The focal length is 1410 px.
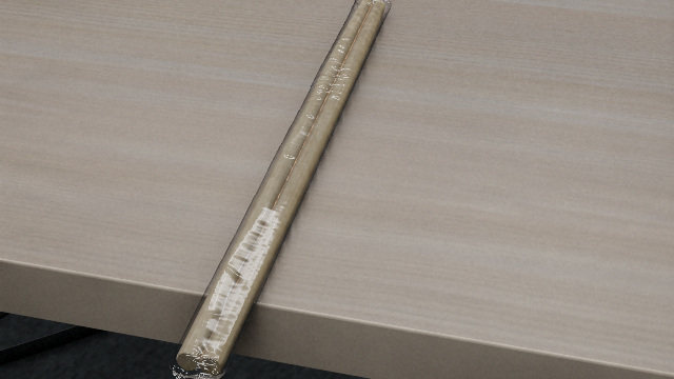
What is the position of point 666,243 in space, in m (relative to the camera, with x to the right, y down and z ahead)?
(0.082, 0.014, 0.351)

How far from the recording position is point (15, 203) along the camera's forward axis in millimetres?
374

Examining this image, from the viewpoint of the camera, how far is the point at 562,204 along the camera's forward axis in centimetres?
36.8

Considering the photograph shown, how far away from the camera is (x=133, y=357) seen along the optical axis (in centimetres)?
123.8

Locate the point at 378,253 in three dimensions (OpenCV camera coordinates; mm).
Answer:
(10, 16, 350)

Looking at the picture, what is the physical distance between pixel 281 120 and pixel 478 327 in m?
0.113

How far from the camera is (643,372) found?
0.309 metres

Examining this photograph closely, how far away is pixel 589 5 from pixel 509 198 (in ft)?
0.427

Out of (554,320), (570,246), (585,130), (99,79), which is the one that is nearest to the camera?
(554,320)

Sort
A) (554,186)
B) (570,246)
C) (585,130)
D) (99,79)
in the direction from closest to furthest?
(570,246) < (554,186) < (585,130) < (99,79)

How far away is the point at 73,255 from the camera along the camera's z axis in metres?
0.352

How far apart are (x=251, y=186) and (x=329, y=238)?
3.4 cm

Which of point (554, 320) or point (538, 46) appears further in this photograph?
point (538, 46)

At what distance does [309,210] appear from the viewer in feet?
1.208

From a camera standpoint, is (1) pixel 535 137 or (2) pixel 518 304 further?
(1) pixel 535 137

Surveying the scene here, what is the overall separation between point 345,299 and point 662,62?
15.9 centimetres

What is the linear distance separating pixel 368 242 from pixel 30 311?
0.088m

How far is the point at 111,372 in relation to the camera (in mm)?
1221

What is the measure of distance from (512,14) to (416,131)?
88 millimetres

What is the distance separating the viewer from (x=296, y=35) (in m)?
0.461

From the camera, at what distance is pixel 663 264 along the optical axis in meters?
0.343

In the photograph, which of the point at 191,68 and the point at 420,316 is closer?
the point at 420,316

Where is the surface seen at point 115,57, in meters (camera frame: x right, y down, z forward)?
(-0.071, -0.042, 0.450)
